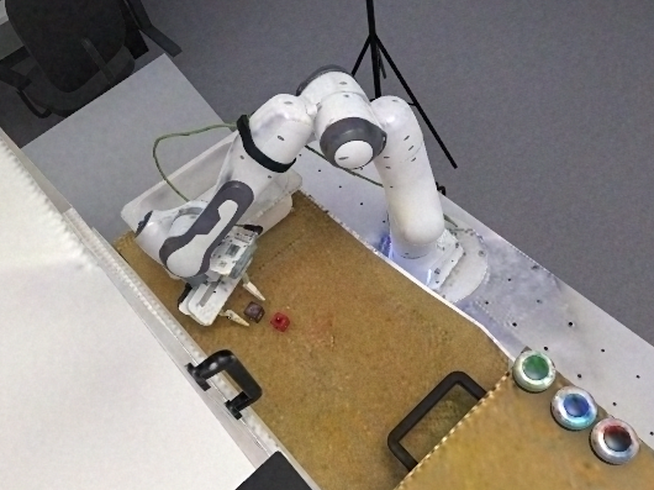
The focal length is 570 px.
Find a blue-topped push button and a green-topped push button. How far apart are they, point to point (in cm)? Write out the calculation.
Blue-topped push button: pixel (563, 416), depth ≈ 95.8 cm
Green-topped push button: pixel (523, 383), depth ≈ 99.7 cm
Offset across the image ≈ 7.1 cm
Depth offset = 99.7 − 95.8 = 3.9 cm
Straight-line distance = √(offset across the image² + depth offset²) = √(7.1² + 3.9²) = 8.1 cm
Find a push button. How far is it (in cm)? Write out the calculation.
Pixel: (627, 454)
Opposite edges: (598, 457), (630, 425)
Size in the image = √((630 − 598)² + (457 − 425)²) = 45 px
True size ≈ 7.4 cm
Distance from the camera = focal length × true size / size in the image = 570 × 7.4 / 45 = 93.7 cm
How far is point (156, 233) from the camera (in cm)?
119.3
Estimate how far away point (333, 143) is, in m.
0.980
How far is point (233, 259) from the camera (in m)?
1.204
